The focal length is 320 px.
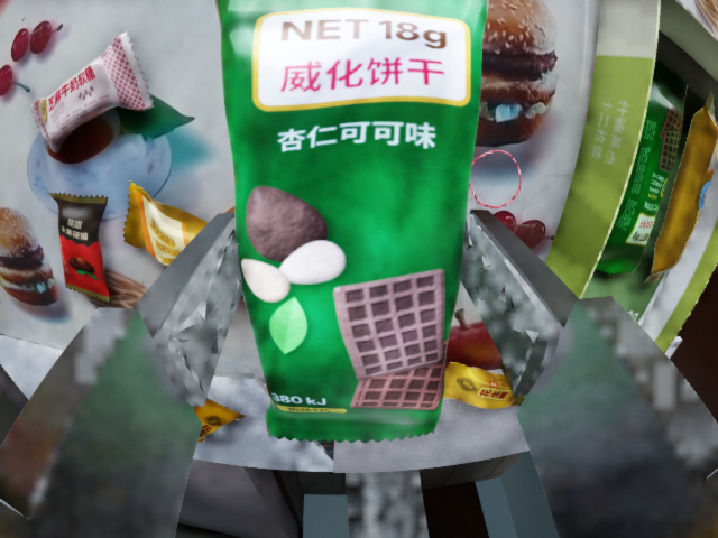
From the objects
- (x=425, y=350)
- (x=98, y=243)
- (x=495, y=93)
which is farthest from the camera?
(x=98, y=243)

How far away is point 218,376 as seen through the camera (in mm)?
199

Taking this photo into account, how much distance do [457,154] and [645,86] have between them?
11.4 cm

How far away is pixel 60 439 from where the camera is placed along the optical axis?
0.053 feet

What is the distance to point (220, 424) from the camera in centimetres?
20.5

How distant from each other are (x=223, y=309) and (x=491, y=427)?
0.286 metres

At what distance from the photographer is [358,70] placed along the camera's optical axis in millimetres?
51

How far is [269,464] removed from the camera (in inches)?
10.92

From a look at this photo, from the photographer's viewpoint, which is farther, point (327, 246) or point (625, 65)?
point (625, 65)

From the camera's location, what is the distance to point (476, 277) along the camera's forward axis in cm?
6.3

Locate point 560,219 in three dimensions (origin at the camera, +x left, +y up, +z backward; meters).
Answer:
(-0.111, 0.027, -0.152)

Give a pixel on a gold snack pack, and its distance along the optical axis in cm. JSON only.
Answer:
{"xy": [668, 257], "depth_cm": 14.4}

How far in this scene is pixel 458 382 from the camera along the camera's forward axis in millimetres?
202

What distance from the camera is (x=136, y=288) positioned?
163 mm

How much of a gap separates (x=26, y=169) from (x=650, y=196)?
1.195 ft

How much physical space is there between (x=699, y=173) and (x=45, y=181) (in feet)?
1.295

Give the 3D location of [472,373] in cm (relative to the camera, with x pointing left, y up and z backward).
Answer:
(-7.5, -7.0, -19.7)

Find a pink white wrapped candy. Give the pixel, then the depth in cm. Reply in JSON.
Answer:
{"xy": [62, 110], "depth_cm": 8.9}

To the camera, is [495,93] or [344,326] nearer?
[344,326]

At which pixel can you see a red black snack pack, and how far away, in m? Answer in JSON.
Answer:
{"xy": [80, 269], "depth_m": 0.141}

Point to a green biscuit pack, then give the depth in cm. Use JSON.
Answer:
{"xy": [316, 253], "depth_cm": 6.3}
